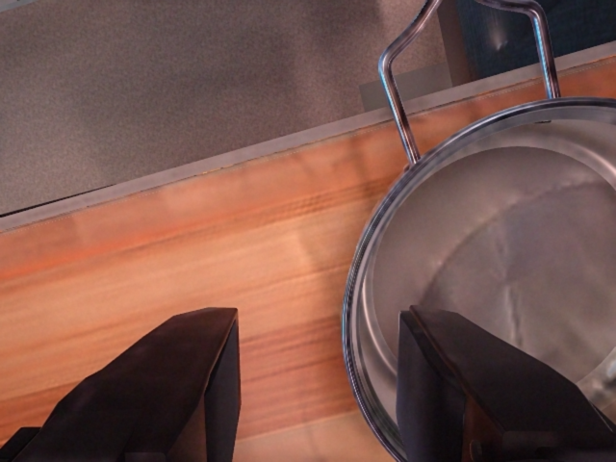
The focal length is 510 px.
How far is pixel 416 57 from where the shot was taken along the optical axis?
0.62 m

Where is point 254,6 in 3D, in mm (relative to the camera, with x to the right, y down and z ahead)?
(-64, -271, 612)

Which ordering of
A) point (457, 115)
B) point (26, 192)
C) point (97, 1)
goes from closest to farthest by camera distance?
point (457, 115)
point (97, 1)
point (26, 192)

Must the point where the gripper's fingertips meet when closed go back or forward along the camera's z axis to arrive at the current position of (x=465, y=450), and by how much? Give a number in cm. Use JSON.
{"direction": "back", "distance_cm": 3.8}

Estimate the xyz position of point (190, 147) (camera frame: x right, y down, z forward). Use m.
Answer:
(-0.149, -0.105, 0.642)

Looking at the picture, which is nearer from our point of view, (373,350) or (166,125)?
(373,350)

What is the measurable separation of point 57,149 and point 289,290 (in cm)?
59.9

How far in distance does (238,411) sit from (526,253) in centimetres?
9.0

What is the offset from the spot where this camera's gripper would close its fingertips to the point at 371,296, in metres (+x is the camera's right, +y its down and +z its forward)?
(0.016, -0.006, 0.043)

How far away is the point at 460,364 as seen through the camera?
0.219ft

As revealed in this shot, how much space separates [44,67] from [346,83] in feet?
1.22

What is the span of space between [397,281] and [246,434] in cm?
6.4

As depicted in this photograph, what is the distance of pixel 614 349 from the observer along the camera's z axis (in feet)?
0.48

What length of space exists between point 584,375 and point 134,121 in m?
0.60

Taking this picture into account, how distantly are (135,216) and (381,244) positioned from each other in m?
0.07

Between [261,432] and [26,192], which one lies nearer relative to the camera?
[261,432]

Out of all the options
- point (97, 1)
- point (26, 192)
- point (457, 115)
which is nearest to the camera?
point (457, 115)

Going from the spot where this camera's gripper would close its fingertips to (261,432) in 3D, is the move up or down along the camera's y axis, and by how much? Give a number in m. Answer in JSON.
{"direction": "down", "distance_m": 0.036}

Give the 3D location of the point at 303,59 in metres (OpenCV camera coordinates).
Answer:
(-0.005, -0.211, 0.624)

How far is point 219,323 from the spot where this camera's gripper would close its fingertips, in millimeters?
22

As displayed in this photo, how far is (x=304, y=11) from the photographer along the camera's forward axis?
0.61 metres

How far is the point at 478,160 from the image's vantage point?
0.442 feet

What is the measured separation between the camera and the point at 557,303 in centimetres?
14.3

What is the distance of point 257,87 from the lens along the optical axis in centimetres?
62.9

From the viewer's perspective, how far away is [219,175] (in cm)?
13.7

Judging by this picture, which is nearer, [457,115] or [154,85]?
[457,115]

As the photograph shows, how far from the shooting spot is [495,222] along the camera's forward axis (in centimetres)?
13.8
